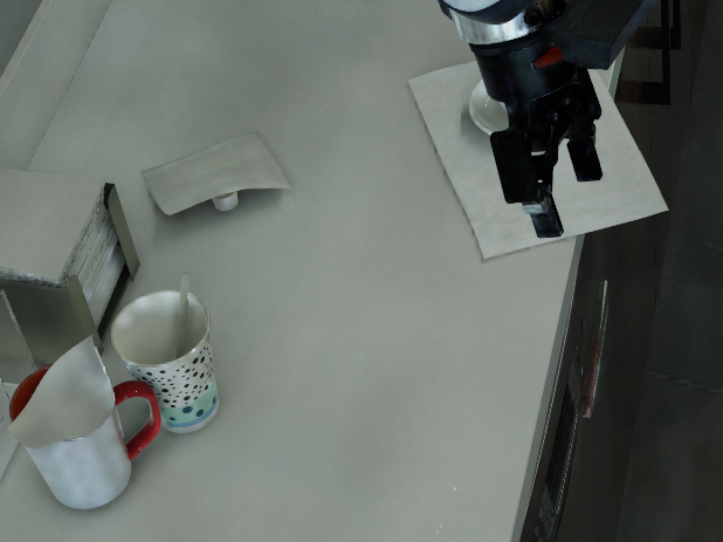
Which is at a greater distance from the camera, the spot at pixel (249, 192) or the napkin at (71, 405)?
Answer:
the spot at pixel (249, 192)
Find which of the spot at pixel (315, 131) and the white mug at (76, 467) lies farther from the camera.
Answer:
the spot at pixel (315, 131)
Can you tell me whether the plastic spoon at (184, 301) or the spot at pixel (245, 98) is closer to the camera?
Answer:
the plastic spoon at (184, 301)
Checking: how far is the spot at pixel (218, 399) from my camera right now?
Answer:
5.5 feet
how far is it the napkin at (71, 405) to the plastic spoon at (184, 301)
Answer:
0.5 feet
